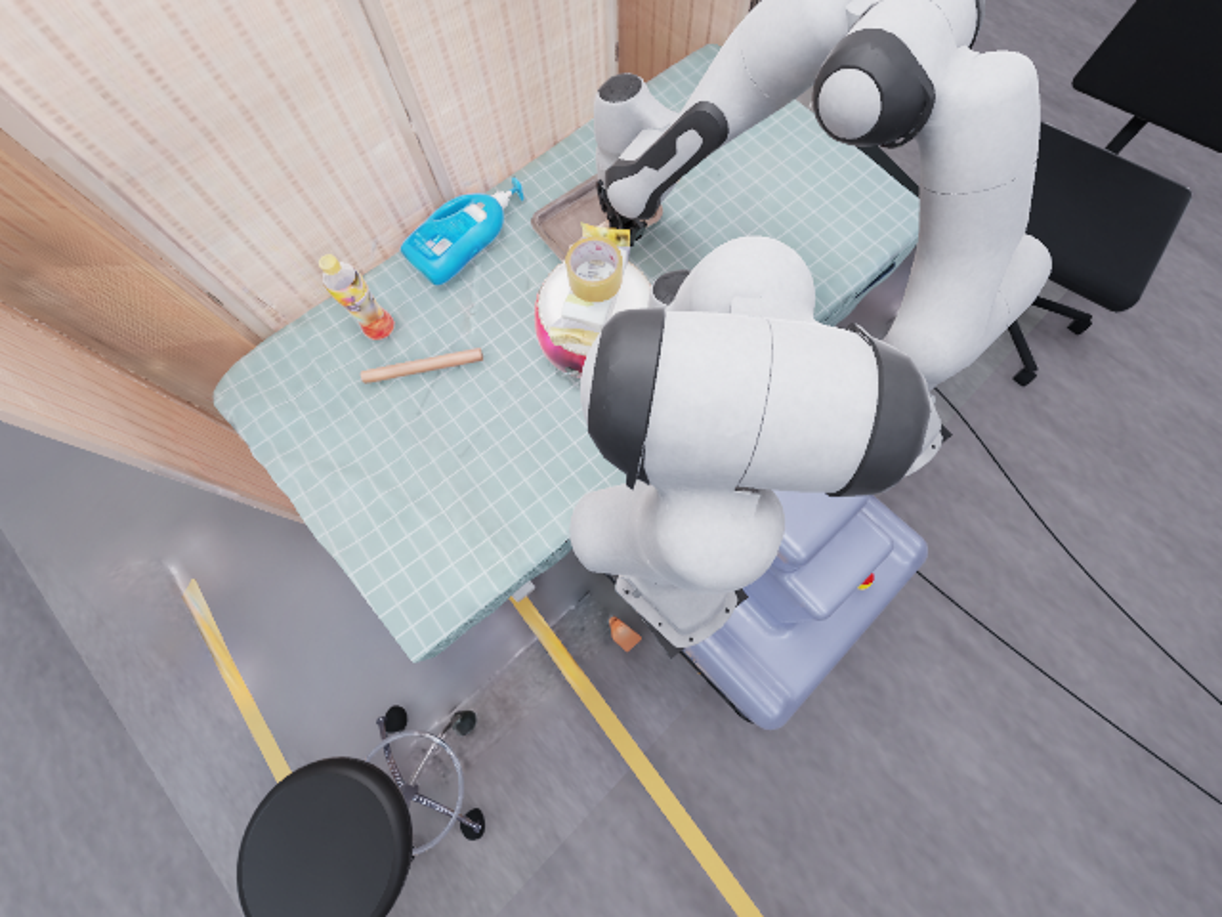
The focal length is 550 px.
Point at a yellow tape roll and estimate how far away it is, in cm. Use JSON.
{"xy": [575, 251], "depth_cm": 93.5}
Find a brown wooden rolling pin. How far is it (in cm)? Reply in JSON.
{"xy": [394, 369], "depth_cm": 110.0}
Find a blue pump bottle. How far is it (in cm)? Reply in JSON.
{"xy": [445, 234], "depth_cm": 114.9}
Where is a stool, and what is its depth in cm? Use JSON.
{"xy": [342, 839], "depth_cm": 102.1}
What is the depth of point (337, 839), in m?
1.021
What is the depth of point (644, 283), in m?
1.026
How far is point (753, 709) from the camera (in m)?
1.291
